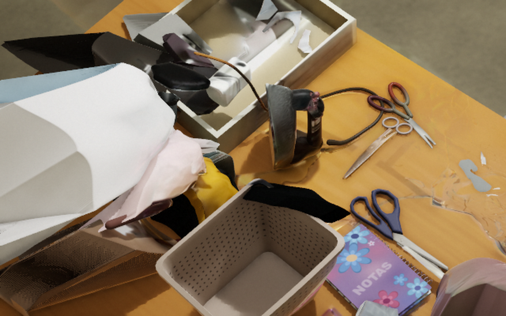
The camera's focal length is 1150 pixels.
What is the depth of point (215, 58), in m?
2.361
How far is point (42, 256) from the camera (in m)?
2.244
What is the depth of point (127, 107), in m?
2.275
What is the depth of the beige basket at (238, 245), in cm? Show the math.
Actual span: about 24.6 cm
Edges: (209, 216), (303, 306)
Span in the image = sqrt((303 - 209)^2 + (306 - 216)^2) = 130 px
Distance from the camera = focal length * actual span / span in the image = 1150 * 24.6 / 130 = 217.6 cm
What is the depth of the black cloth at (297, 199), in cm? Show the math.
Actual span: about 19.4 cm
Edges: (252, 187), (349, 214)
Span in the image = sqrt((349 - 252)^2 + (214 - 187)^2) = 101 px
Distance from the camera = focal length * actual span / span in the image = 1150 * 19.4 / 101 = 220.9 cm
